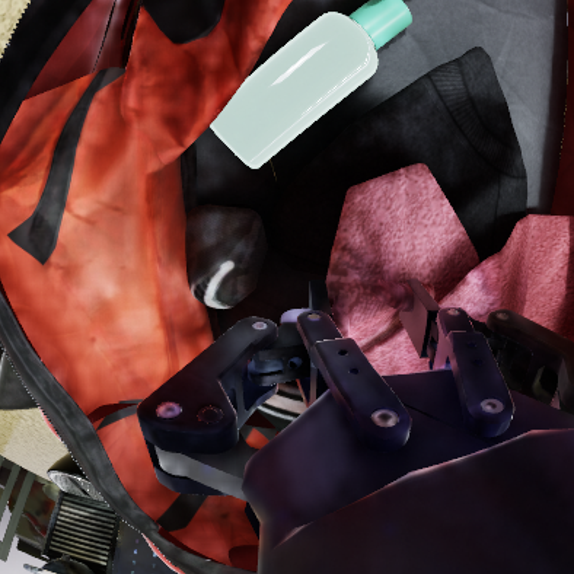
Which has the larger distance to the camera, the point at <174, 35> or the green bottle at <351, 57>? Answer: green bottle at <351, 57>
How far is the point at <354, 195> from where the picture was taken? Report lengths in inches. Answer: 6.0
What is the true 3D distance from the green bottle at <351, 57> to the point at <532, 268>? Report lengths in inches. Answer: 6.4
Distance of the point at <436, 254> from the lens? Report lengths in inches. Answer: 6.6
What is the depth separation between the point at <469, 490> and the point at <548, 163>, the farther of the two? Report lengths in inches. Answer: 6.7
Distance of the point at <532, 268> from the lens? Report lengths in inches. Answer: 7.5
